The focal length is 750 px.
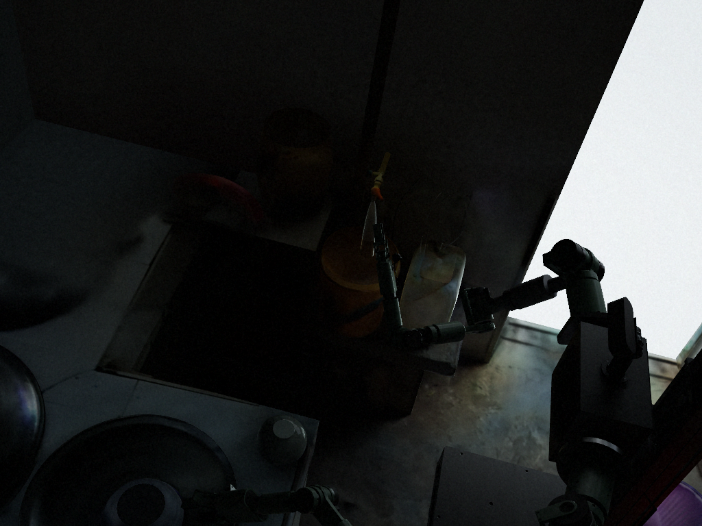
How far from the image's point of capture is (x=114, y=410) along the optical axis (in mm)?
2102

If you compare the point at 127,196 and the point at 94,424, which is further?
the point at 127,196

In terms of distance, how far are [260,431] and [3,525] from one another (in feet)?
2.190

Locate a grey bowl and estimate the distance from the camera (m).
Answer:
[278,439], 2.033 m

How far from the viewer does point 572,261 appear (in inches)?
79.34

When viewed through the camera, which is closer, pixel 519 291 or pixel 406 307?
pixel 519 291

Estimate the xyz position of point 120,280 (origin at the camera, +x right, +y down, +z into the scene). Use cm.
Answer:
(-74.8, 5.7, 243.5)

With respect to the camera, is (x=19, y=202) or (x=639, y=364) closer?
(x=639, y=364)

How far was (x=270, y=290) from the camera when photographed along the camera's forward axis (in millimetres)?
2839

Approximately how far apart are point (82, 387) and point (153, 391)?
197mm

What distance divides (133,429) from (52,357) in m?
0.365

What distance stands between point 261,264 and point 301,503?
123.8 cm

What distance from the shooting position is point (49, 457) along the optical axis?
1941 millimetres

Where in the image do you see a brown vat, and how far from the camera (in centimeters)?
(281, 162), 254.2 centimeters

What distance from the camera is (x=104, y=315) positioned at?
232.8 cm

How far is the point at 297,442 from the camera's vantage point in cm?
204.6

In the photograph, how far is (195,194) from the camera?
2.667 m

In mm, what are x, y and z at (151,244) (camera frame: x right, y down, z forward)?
(-683, -64, 2566)

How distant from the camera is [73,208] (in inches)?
103.82
